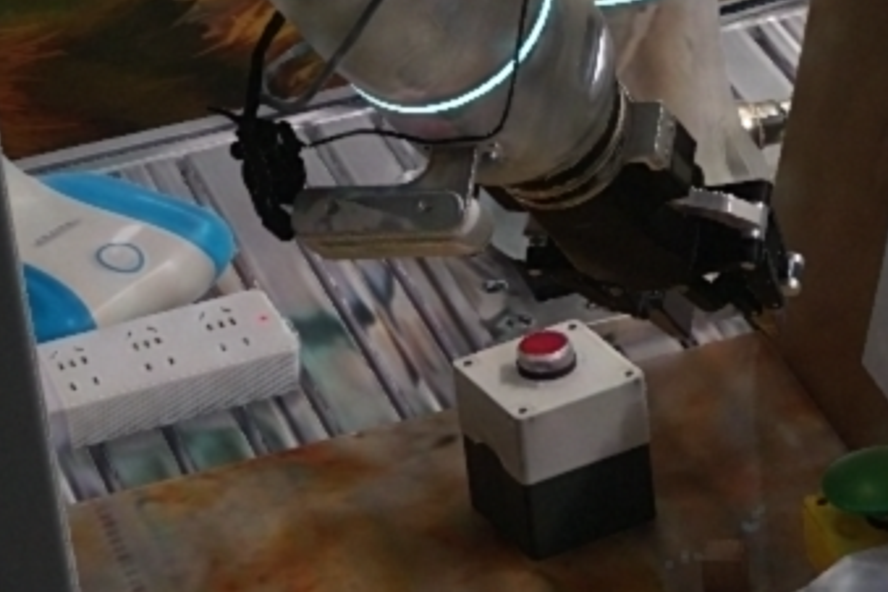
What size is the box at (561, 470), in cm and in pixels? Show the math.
True span ≈ 11.1 cm
Opposite edges: (541, 330), (573, 549)
Span in pixels = √((573 - 541)² + (549 - 330)²) = 221 px
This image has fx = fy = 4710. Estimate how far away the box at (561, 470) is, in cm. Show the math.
Distance = focal length · true span / span in pixels = 4710 · 11.1 / 221 = 236.6 cm
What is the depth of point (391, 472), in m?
2.443
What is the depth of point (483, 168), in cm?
197.5
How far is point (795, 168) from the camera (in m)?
2.488
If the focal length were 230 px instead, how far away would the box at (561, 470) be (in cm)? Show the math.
Distance = focal length · true span / span in pixels = 230 · 11.1 / 221 = 11.6 cm
